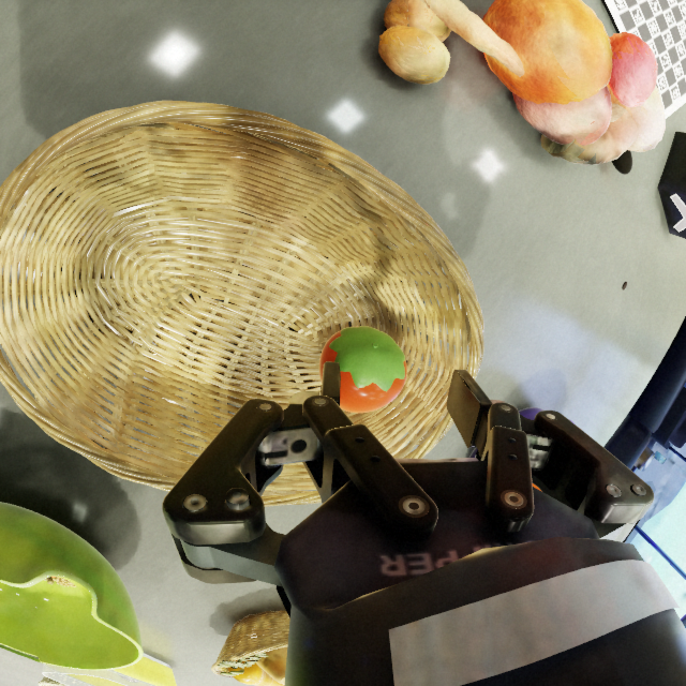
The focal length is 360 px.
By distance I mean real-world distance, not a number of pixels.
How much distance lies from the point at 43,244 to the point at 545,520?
192mm

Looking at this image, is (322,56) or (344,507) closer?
(344,507)

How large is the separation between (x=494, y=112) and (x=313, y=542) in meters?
0.239

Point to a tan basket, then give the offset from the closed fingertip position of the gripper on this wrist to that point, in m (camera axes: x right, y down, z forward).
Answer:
(138, 244), offset (-0.119, -0.063, -0.032)

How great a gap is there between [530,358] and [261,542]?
287mm

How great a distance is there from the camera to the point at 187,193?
13.3 cm

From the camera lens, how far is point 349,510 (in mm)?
77

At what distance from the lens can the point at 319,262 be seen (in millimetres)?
178

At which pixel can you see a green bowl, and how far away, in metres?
(90, 628), 0.186 metres

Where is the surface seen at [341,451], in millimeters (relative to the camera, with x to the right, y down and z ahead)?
(0, 29, 91)

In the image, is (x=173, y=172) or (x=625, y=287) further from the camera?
(x=625, y=287)

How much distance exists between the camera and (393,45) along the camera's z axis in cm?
12.5

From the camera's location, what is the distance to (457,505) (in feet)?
0.260

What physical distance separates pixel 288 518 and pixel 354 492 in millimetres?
214

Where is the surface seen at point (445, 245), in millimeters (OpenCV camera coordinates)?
(41, -39, 135)

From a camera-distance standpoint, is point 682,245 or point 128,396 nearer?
point 128,396

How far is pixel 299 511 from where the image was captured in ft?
0.868

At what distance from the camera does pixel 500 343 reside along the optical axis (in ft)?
0.860

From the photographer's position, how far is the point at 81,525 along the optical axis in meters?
0.196
